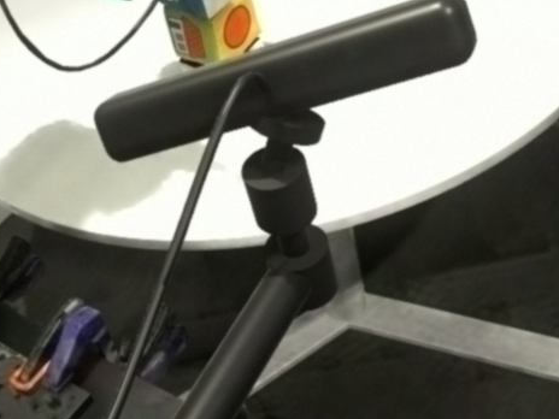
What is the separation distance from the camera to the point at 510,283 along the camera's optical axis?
2.05m

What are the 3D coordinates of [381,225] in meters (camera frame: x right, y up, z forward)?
(0.198, -0.031, 2.216)

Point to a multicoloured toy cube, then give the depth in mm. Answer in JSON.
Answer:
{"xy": [215, 36], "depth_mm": 1288}

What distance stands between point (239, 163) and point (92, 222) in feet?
0.61

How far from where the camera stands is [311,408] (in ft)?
6.40

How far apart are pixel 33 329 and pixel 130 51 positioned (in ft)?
1.71

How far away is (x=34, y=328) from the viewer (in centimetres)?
114.0

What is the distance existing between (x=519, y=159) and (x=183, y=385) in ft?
2.65

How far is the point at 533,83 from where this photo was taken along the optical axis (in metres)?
1.32

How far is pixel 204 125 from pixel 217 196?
2.605 ft

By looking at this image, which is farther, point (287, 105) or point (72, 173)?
point (72, 173)

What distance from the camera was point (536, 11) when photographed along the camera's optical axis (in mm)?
1409

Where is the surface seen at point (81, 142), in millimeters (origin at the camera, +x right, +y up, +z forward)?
(-251, 85, 1410)

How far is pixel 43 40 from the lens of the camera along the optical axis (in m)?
1.59

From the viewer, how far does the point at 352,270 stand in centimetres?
197.7

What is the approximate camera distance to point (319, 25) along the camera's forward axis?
1.48 m
